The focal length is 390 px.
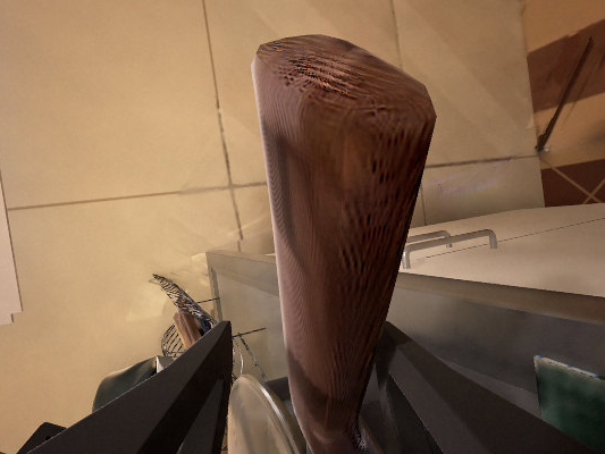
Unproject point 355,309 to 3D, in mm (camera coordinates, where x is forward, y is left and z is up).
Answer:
(72, -10, -15)

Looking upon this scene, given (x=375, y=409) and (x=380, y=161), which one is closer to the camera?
(x=380, y=161)

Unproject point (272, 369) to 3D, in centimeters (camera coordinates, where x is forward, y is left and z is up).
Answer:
(48.6, 3.7, -17.7)

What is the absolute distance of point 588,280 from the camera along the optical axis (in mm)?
266

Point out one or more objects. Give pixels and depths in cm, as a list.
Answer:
- saucepan (341, 98): 4.9 cm

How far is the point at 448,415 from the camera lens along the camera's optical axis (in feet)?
0.214

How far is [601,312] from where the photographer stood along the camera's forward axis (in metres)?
0.138

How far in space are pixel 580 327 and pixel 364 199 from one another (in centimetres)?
12.4

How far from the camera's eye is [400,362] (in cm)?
9.0

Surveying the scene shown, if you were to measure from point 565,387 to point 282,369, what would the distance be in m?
0.349

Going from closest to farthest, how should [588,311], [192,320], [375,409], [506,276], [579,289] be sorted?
1. [588,311]
2. [375,409]
3. [579,289]
4. [506,276]
5. [192,320]

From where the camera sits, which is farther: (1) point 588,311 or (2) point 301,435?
(2) point 301,435

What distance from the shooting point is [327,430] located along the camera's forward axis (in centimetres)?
11.4

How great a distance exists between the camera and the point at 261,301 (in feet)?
1.604

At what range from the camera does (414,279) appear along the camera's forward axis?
236 mm

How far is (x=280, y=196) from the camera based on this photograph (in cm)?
7.3

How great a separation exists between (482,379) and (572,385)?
0.160 ft

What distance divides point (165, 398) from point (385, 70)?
6.4cm
